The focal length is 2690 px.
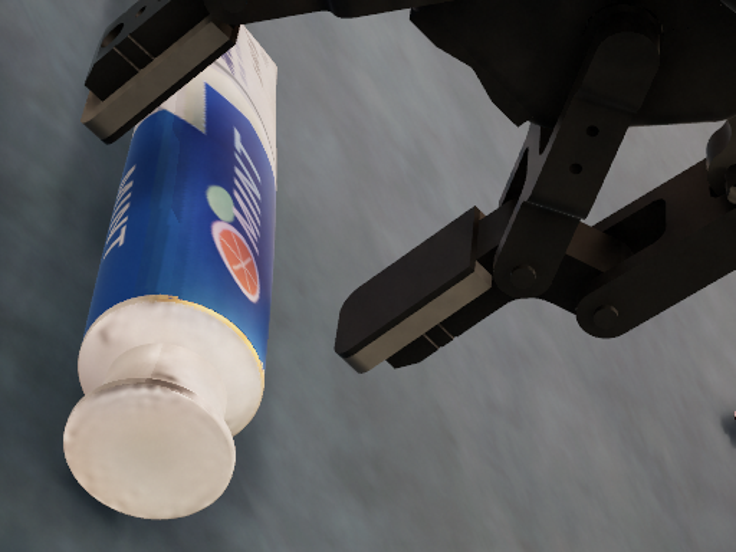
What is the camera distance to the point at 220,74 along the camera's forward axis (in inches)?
23.12

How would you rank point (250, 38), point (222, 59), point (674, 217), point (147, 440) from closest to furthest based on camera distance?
point (147, 440) < point (674, 217) < point (222, 59) < point (250, 38)

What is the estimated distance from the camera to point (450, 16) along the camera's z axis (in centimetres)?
50.2

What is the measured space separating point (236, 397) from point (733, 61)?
0.113 metres

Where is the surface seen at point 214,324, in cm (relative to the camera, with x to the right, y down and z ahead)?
(-2.9, 0.9, 50.6)

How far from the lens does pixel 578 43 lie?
0.503 metres

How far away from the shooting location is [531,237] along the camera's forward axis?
0.528 metres

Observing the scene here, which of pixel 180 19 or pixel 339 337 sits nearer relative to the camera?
pixel 180 19

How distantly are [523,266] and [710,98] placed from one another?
0.170ft

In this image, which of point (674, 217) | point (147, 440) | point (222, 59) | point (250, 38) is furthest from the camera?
point (250, 38)

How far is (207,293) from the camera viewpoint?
51.0 cm

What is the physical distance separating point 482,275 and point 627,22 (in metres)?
0.068

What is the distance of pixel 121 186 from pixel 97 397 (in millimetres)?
76

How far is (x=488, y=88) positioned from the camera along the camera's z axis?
512mm

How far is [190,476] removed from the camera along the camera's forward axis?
49.9 centimetres

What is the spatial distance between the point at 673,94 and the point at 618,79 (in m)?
0.016

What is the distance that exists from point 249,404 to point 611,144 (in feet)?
0.279

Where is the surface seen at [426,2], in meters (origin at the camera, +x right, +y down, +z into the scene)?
(0.011, -0.050, 0.494)

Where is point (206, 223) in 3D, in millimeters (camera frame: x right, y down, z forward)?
(-32, -10, 530)

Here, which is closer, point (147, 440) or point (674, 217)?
point (147, 440)

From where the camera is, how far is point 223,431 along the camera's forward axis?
1.612 feet

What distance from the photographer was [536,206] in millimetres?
523
